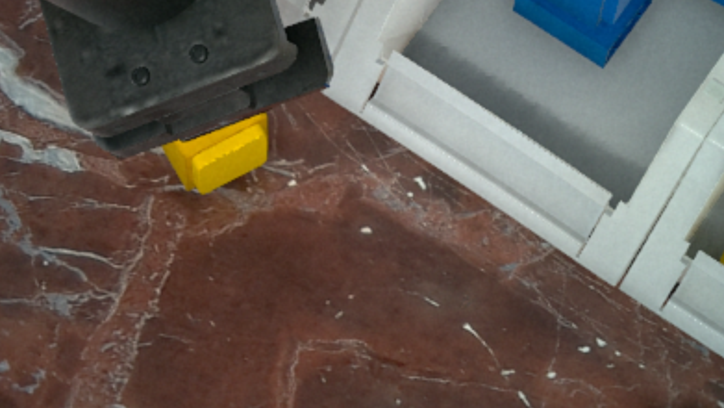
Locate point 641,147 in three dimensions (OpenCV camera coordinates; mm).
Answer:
(97, -20, 969)

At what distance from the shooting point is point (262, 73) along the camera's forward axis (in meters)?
0.769

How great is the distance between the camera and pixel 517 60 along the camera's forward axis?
3.214ft

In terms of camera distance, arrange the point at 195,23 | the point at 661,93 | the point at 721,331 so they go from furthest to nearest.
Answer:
1. the point at 661,93
2. the point at 721,331
3. the point at 195,23

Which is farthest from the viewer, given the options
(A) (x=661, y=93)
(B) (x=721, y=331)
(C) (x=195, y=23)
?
(A) (x=661, y=93)

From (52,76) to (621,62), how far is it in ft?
0.654

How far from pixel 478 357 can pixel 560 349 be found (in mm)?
28

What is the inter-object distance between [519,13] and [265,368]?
0.513ft

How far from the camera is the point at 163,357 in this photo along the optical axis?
0.943 meters

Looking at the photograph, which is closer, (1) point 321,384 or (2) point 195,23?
(2) point 195,23

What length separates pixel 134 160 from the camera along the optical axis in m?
0.967

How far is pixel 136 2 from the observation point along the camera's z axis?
751 millimetres

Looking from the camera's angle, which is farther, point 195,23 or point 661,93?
point 661,93

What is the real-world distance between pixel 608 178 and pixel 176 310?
155 mm

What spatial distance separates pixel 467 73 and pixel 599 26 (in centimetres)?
4.9

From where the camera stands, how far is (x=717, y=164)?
0.890m

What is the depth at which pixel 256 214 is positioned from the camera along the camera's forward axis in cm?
96.1

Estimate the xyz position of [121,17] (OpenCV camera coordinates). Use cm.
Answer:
(-6.6, -5.1, 76.0)

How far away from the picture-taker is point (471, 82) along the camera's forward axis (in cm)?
97.6

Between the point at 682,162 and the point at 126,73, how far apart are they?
0.686ft

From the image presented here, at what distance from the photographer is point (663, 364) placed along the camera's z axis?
0.946m

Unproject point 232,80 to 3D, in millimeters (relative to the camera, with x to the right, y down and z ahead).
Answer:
(-36, -34, 768)

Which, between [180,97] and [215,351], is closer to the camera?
[180,97]
